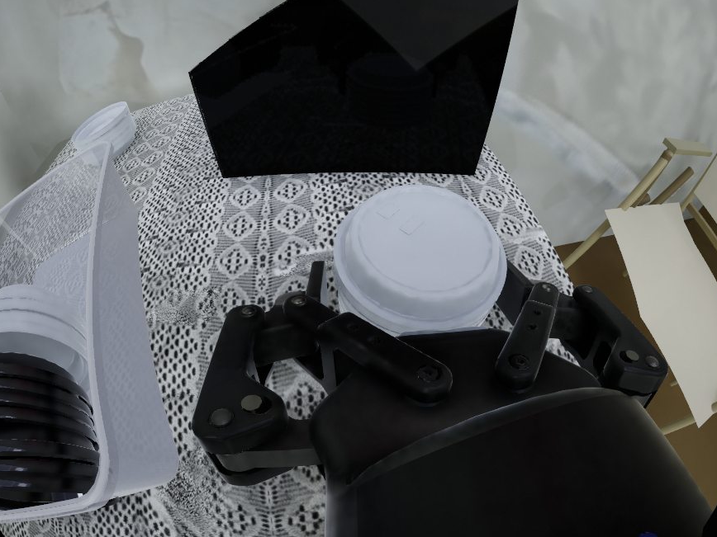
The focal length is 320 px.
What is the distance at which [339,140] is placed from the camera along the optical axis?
0.704ft

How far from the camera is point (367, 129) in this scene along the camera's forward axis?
8.15 inches

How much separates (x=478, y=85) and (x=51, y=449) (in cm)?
29.4

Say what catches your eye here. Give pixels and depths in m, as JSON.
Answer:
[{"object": "black organizer", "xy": [353, 59], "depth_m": 0.164}]

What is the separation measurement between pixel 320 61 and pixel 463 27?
89mm

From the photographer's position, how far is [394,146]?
0.218 meters

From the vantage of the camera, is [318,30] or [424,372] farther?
[318,30]

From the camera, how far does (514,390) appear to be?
0.235ft

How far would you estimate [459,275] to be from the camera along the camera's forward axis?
0.406 feet

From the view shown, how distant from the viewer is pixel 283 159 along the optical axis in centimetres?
22.8

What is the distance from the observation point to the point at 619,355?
2.93 inches

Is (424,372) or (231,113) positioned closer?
(424,372)

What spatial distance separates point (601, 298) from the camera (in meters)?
0.103

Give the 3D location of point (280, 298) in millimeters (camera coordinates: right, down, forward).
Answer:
(-32, 12, 127)

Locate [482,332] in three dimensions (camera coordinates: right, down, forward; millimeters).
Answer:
(40, 21, 96)

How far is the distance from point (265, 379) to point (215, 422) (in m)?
0.045

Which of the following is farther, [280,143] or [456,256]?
[280,143]

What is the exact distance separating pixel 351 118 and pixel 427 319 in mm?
147
